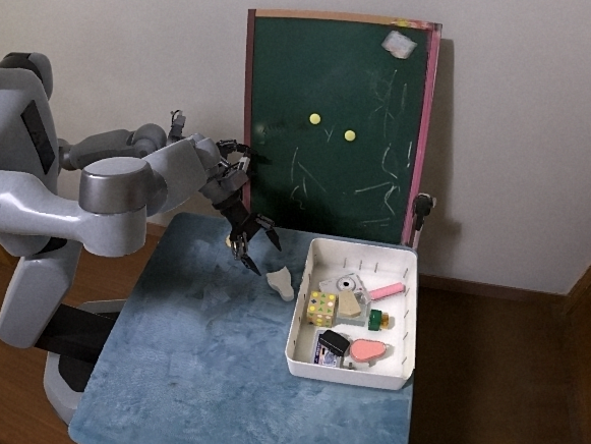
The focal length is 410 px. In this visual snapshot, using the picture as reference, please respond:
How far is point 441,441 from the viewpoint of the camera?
1276mm

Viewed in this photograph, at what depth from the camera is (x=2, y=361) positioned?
1470 millimetres

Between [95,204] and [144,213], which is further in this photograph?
[144,213]

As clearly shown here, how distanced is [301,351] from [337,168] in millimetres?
549

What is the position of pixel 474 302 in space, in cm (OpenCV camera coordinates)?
(81.7, 37.6, 170.8)

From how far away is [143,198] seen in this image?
48.9cm

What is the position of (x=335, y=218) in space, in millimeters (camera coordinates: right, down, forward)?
(121, -11, 1227)

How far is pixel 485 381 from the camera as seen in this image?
1432 mm

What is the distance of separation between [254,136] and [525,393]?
1.440 metres

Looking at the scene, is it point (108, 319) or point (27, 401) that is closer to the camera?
point (108, 319)

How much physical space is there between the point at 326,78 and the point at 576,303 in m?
1.532

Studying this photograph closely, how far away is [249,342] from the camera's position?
2.798 feet

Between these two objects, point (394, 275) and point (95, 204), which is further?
point (394, 275)

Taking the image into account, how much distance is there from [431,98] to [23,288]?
1.164 metres

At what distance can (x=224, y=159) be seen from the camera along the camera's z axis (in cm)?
102.6

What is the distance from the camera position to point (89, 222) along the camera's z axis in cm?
45.3

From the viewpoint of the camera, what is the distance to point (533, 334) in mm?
1565

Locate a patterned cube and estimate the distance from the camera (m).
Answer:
(319, 309), 0.846 m

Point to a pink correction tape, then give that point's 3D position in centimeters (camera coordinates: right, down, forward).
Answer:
(360,351), at (12.9, 26.3, 78.5)
